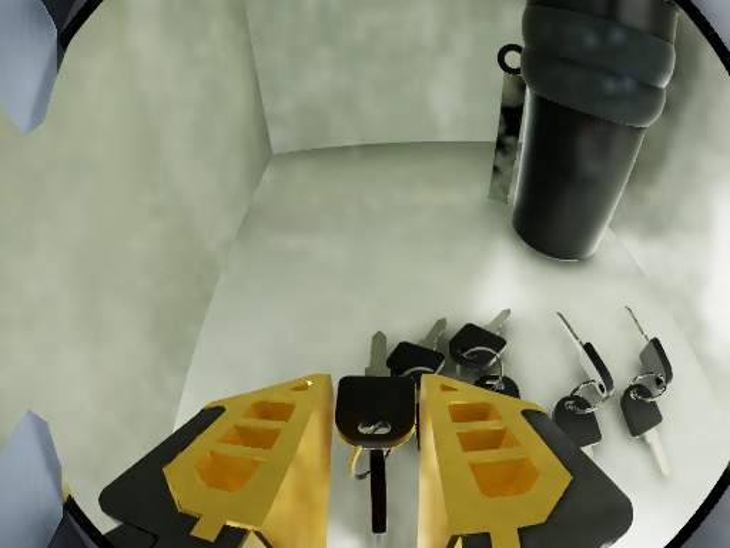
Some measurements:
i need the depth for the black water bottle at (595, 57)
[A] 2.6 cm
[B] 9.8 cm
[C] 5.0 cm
[B] 9.8 cm
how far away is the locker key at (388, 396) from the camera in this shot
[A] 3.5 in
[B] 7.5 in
[A] 3.5 in
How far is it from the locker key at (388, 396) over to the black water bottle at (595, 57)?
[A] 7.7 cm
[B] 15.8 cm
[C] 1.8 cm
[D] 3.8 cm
[B] 15.8 cm
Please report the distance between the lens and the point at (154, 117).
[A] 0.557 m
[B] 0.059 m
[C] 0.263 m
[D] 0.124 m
[D] 0.124 m
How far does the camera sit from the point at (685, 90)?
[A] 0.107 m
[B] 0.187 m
[A] 0.107 m
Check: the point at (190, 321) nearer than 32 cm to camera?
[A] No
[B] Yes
[B] Yes
